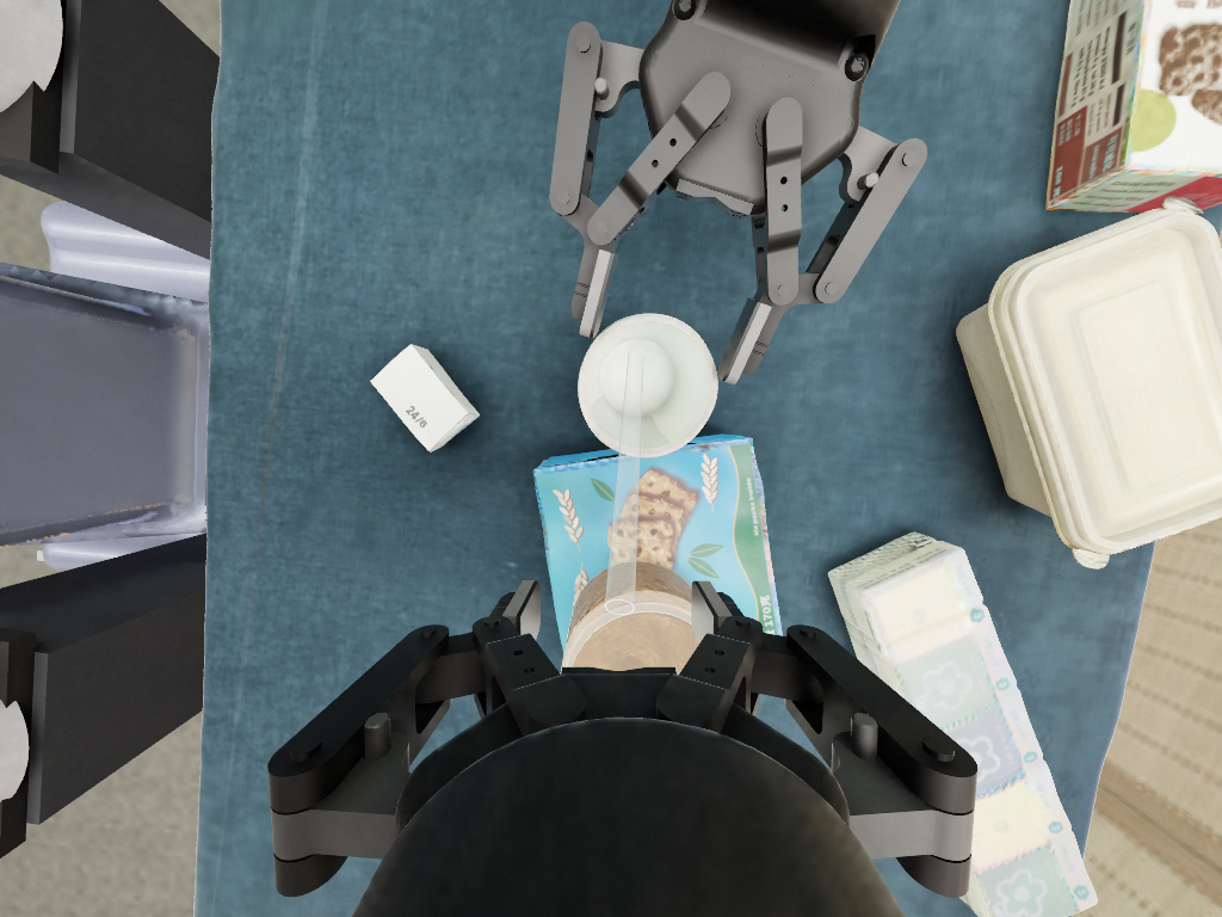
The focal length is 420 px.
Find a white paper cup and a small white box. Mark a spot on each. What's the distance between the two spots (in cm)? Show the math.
White paper cup: at (680, 371), depth ≈ 27.0 cm
Small white box: at (427, 395), depth ≈ 27.1 cm
Gap in the image plane ≈ 16.3 cm
Depth gap = 27.1 - 27.0 = 0.1 cm
Straight-line distance = √(gap in the image plane² + depth gap²) = √(16.3² + 0.1²) = 16.3 cm
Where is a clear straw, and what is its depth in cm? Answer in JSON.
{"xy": [628, 492], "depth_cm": 17.9}
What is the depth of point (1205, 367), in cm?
23.5
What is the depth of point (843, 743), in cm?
9.6
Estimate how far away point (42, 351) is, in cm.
32.8
